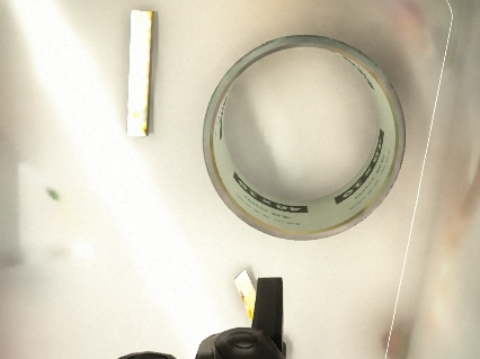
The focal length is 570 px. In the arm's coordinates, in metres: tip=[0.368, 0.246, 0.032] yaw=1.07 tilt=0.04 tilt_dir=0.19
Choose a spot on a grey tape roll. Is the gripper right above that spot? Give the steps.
Grey tape roll: pixel (345, 215)
Where the gripper would land: (354, 217)
Gap right in the image: about -0.004 m
Gap up in the image: about -0.001 m
Image right, in the arm's axes = (cos(yaw), sin(yaw)) = (cos(1.07), sin(1.07)) = (0.480, 0.877)
Image up, in the arm's axes = (-sin(yaw), cos(yaw)) = (-0.877, 0.480)
Move = gap right * image right + gap up * image up = -0.004 * (0.480, 0.877) + (-0.001) * (-0.877, 0.480) = (-0.001, -0.004) m
Target = tip + move = (0.368, 0.246) + (-0.001, -0.004) = (0.367, 0.242) m
Length of the move = sqrt((-0.001)^2 + (-0.004)^2) = 0.004 m
Lined up (within 0.02 m)? 0.004 < 0.02, so yes
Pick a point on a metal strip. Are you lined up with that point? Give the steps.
Metal strip: pixel (139, 104)
Where the gripper would land: (354, 217)
Gap right in the image: about -0.096 m
Gap up in the image: about 0.043 m
Image right, in the arm's axes = (cos(yaw), sin(yaw)) = (cos(1.07), sin(1.07)) = (0.480, 0.877)
Image up, in the arm's axes = (-sin(yaw), cos(yaw)) = (-0.877, 0.480)
Move = gap right * image right + gap up * image up = -0.096 * (0.480, 0.877) + 0.043 * (-0.877, 0.480) = (-0.084, -0.064) m
Target = tip + move = (0.368, 0.246) + (-0.084, -0.064) = (0.284, 0.182) m
Length of the move = sqrt((-0.084)^2 + (-0.064)^2) = 0.106 m
Lined up (within 0.02 m)? 0.106 >= 0.02, so no
